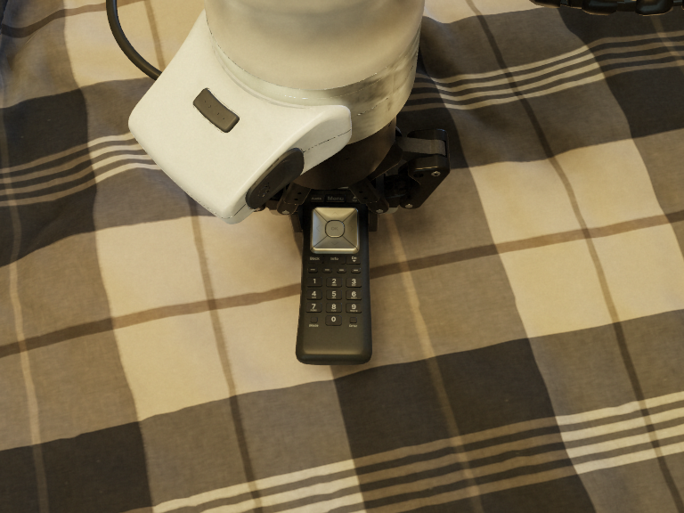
Q1. Could you check which is nearer to the camera, the surface at [276, 109] or the surface at [304, 221]? Reply in plain English.
A1. The surface at [276, 109] is nearer.

Q2. depth from camera for the surface at [31, 378]
(in millimetres) Reply in plain English.
A2. That's 520 millimetres.

Q3. From the camera, how far is the surface at [430, 166], in millimetres? Reply in plain English.
A3. I'd say 385 millimetres.

Q4. What is the depth value of the surface at [590, 403], in millimetres? Reply in plain English.
A4. That's 507 millimetres.

Q5. Say whether the surface at [354, 234] is located less than 200 millimetres from the camera that shot this. (Y/N)
A5. N

